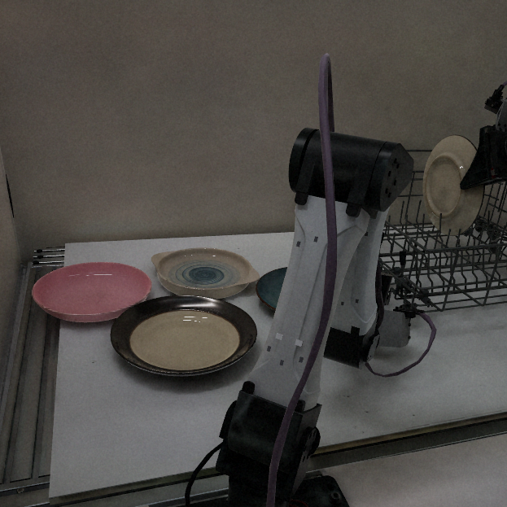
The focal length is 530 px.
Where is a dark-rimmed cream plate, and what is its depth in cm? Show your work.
Position in the image: (212, 322)
Opposite edges: (110, 335), (256, 335)
Size in the image = 256 - 110 = 146 px
True size ≈ 22.3 cm
Distance from the camera = focal length * true size / size in the image = 530 * 22.3 / 146 = 81.0 cm
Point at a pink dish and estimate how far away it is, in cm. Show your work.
Position in the image: (56, 293)
Opposite edges: (31, 292), (150, 292)
Size in the image = 150 - 31 = 119 px
True size ≈ 19.7 cm
Distance from the camera = focal length * true size / size in the image = 530 * 19.7 / 119 = 87.7 cm
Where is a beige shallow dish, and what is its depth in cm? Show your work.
Position in the image: (201, 273)
Opposite edges: (155, 268), (259, 276)
Size in the image = sqrt((259 - 155)^2 + (276 - 268)^2) = 104 px
True size ≈ 20.3 cm
Distance from the camera = focal length * true size / size in the image = 530 * 20.3 / 104 = 103.5 cm
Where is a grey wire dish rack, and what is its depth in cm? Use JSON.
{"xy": [423, 293], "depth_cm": 95.8}
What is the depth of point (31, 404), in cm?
71.5
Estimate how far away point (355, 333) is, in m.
0.632
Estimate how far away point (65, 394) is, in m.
0.723
